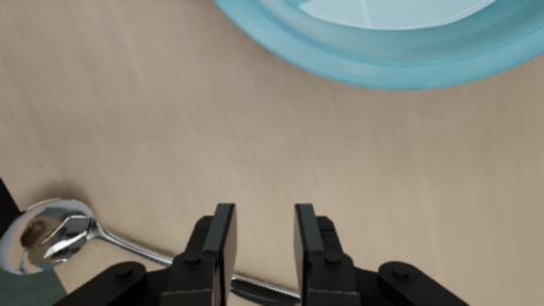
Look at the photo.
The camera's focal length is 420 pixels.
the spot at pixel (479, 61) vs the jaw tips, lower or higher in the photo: higher
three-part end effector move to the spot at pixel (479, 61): 11.0 centimetres right; 5.6 centimetres up; 7.8 centimetres forward
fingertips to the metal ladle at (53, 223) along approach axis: 17.6 centimetres
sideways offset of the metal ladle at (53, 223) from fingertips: 18.2 centimetres left
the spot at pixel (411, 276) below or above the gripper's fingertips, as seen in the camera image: below
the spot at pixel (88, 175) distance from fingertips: 24.0 centimetres
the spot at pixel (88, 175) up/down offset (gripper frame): 4.9 centimetres down
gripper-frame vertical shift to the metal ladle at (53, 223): 9.0 centimetres down
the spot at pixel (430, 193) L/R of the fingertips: right
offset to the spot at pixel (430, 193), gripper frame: 13.4 centimetres right; 6.2 centimetres down; 17.7 centimetres forward
